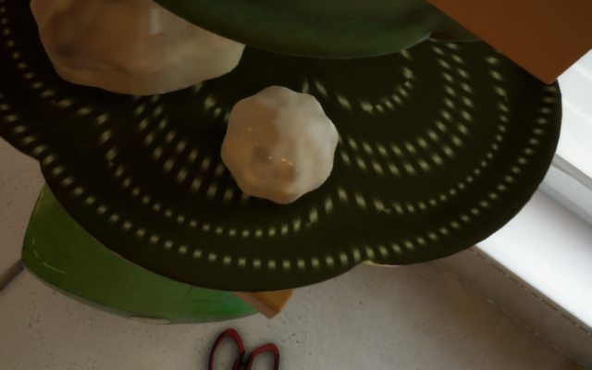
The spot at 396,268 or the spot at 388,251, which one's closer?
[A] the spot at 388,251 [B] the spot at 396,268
A
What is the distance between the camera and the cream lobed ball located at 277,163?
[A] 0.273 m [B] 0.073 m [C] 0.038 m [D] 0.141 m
A
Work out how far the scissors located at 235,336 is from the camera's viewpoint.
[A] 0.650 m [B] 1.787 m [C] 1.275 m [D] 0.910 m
D
